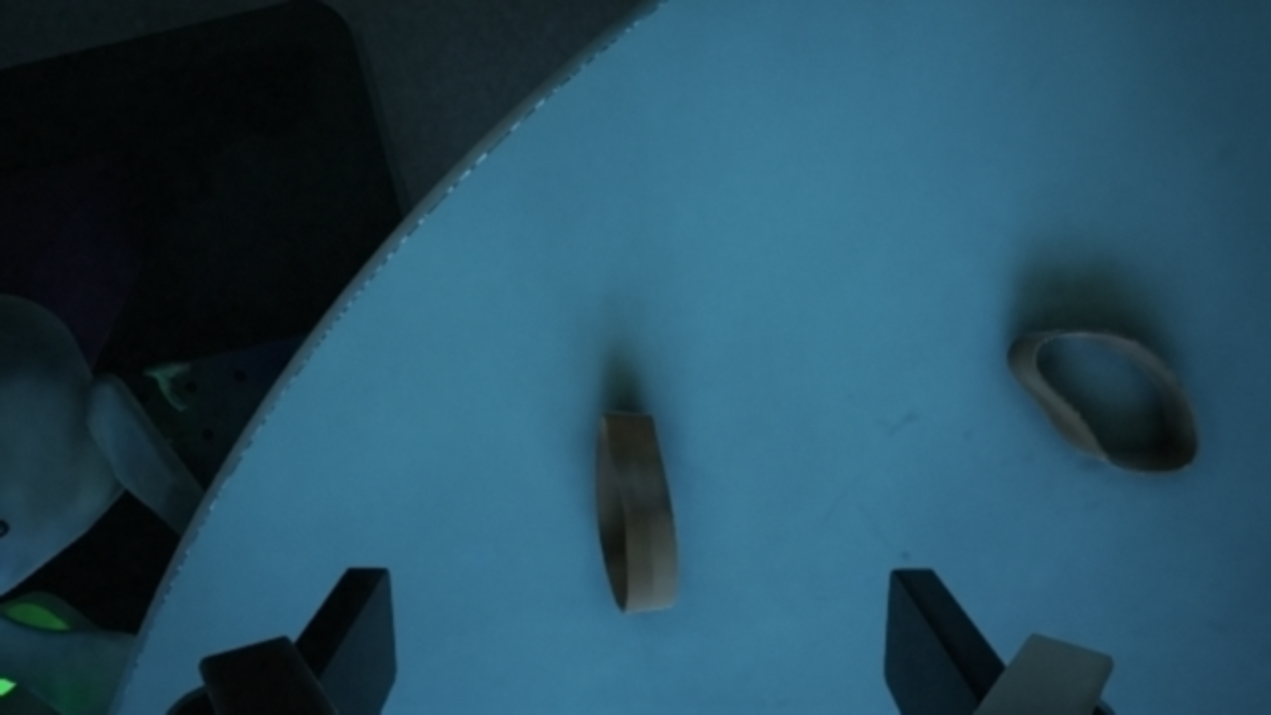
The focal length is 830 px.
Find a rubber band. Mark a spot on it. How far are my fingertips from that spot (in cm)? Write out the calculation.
Where the fingertips would meet: pixel (639, 585), depth ≈ 15.7 cm
Rubber band: pixel (644, 555), depth ≈ 20.3 cm
Ahead = object depth - fingertip depth = 20.3 - 15.7 = 4.6 cm
Right of the fingertips ≈ 0.1 cm
Down from the fingertips ≈ 0.5 cm
Straight-line distance = √(ahead² + right² + down²) = √(4.6² + 0.1² + 0.5²) = 4.6 cm
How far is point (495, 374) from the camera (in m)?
0.223
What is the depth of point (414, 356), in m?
0.221
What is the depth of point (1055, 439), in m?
0.228
